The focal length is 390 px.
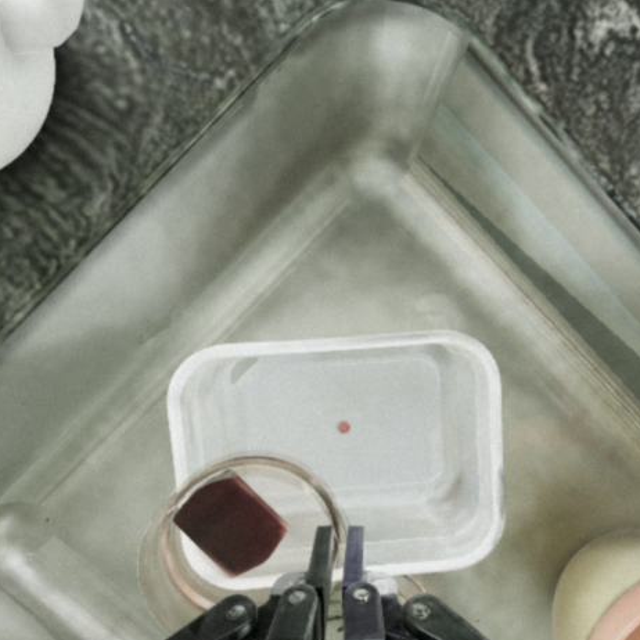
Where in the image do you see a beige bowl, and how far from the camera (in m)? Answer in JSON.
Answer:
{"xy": [581, 586], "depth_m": 0.225}

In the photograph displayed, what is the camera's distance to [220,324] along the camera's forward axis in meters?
0.282

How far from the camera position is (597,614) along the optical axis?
20.2 cm

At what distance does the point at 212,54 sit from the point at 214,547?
18.7 centimetres

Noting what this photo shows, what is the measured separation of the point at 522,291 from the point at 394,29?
17.2 cm

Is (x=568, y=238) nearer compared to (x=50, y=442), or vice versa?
(x=568, y=238)

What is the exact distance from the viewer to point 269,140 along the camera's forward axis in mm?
169

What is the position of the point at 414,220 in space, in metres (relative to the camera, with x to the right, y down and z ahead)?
(0.069, -0.069, 0.265)

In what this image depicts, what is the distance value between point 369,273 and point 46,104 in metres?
0.188

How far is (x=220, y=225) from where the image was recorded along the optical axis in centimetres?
19.9

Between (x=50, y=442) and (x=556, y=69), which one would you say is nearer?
(x=556, y=69)

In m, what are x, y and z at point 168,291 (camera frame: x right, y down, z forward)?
(-0.075, -0.015, 0.215)

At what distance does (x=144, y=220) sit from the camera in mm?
149

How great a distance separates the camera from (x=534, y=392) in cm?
26.6

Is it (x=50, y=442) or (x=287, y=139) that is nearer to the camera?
(x=287, y=139)

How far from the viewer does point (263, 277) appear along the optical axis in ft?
0.909

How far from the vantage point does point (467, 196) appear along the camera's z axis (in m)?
0.208

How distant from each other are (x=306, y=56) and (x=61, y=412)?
0.221 meters
